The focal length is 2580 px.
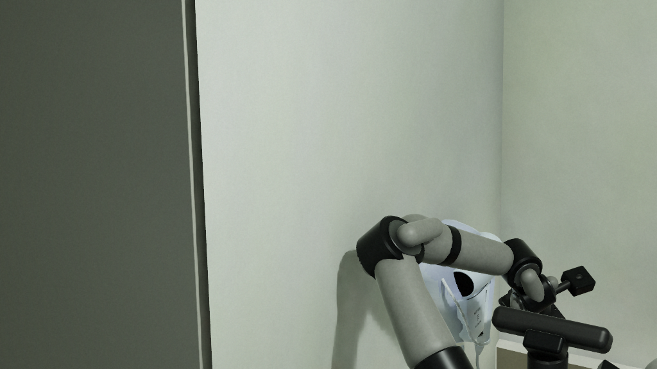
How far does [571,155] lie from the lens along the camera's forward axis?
445.5cm

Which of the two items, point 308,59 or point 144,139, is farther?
point 308,59

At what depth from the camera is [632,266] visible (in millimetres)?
4501

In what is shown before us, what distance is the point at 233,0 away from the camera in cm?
342.3

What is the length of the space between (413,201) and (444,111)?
0.537 ft

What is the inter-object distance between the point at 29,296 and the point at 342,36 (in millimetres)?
594

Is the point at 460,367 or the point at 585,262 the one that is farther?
the point at 585,262

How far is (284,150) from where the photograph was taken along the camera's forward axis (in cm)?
366.4

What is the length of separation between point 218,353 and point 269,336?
16.7 centimetres

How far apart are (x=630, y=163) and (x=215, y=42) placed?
122.3 centimetres

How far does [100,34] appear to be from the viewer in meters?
3.398

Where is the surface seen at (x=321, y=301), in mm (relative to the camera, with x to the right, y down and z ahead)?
(-10, 176, 3892)

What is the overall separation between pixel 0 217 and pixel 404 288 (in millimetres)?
615

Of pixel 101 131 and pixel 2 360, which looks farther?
pixel 2 360

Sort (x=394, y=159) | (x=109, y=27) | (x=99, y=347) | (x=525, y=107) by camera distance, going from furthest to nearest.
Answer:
(x=525, y=107) > (x=394, y=159) > (x=99, y=347) > (x=109, y=27)

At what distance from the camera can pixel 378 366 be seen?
4160 millimetres

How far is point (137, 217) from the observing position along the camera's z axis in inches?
138.05

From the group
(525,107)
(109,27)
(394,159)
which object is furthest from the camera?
(525,107)

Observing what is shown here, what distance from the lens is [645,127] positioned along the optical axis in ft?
14.341

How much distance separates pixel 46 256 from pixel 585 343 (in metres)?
0.788

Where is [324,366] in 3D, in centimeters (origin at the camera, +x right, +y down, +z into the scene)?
(-0.5, 27.9, 395.1)

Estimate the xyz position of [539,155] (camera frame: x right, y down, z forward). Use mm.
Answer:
(367, -51, 4482)

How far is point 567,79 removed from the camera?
4393 mm
